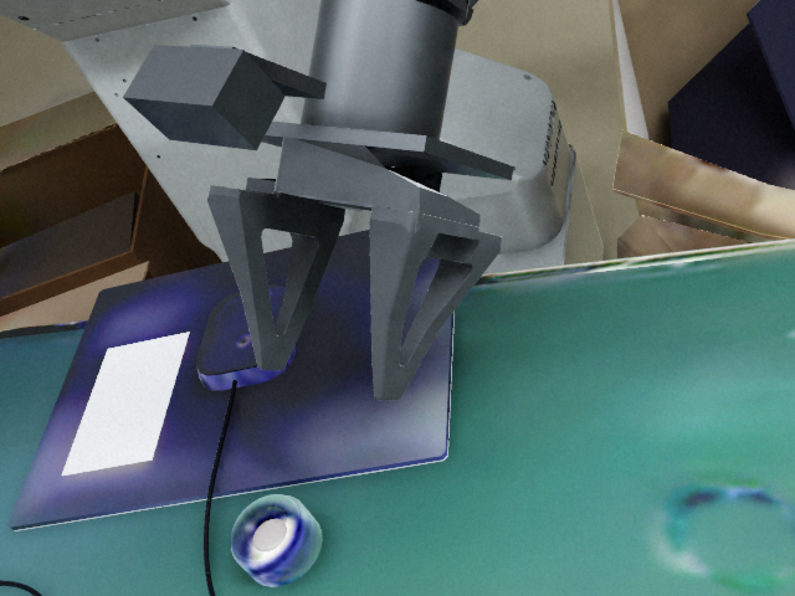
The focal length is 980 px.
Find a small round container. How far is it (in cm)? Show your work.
Location: (273, 530)
Edge pixels: (245, 509), (307, 571)
Apparent size = sqrt((307 - 245)^2 + (571 - 509)^2) = 88 px
True size: about 3.9 cm
Distance from the camera = focal length * true size / apparent size = 980 * 3.9 / 88 = 43.4 cm
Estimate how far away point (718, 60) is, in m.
1.036
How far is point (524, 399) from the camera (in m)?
0.450
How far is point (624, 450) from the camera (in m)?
0.415
